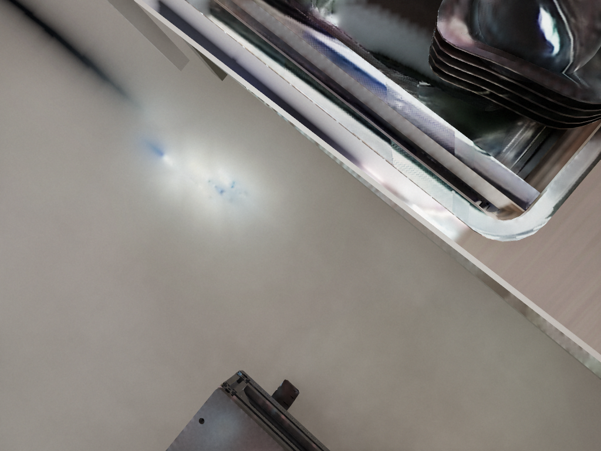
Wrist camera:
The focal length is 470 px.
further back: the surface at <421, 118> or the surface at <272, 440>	the surface at <272, 440>
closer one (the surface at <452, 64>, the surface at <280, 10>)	the surface at <452, 64>
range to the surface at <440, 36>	27.8 cm
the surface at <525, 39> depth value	25.6 cm
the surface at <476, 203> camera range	34.8 cm
